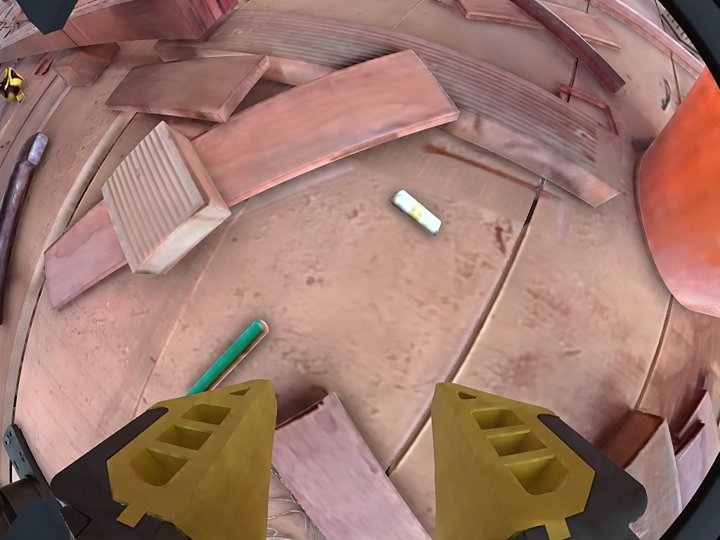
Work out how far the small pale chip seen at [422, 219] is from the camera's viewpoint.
216 mm from the camera.
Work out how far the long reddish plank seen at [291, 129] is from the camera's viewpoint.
192 mm from the camera.
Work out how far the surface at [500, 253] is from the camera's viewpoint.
217 mm from the camera.
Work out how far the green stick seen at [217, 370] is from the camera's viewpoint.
198 mm from the camera.
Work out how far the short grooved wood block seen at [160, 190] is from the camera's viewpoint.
160 mm from the camera.
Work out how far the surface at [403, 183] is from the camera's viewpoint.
227 mm from the camera.
